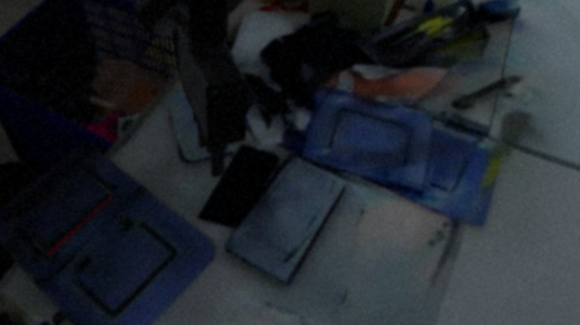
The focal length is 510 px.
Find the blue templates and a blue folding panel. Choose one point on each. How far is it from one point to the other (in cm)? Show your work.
Blue templates: pixel (342, 141), depth ≈ 74.2 cm
Blue folding panel: pixel (118, 251), depth ≈ 59.4 cm
Difference across the image ≈ 32.2 cm
Depth difference = 74.2 - 59.4 = 14.8 cm
Distance = √(difference across the image² + depth difference²) = √(32.2² + 14.8²) = 35.4 cm
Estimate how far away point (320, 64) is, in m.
0.81
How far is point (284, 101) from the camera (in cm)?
76.9
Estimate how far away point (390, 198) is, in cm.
68.9
